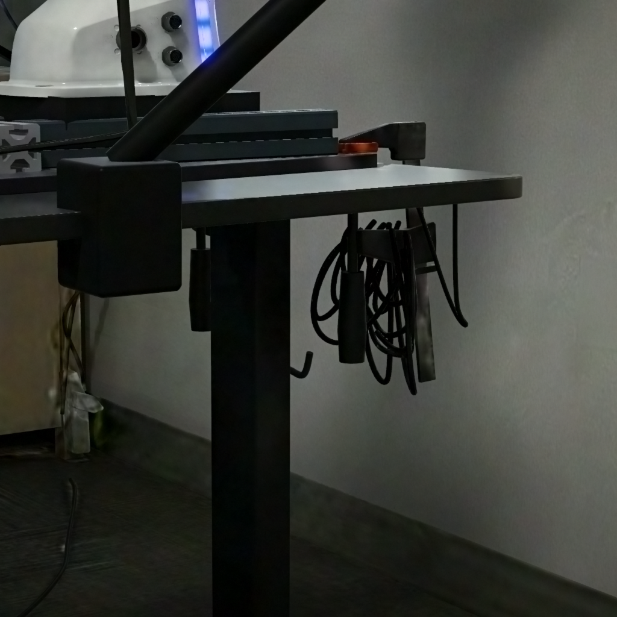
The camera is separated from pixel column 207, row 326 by 1.89 m.
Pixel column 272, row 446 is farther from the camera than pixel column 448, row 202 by 0.25 m.
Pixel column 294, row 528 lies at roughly 3.03 m from the camera.
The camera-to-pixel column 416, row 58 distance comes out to 2.65 m.
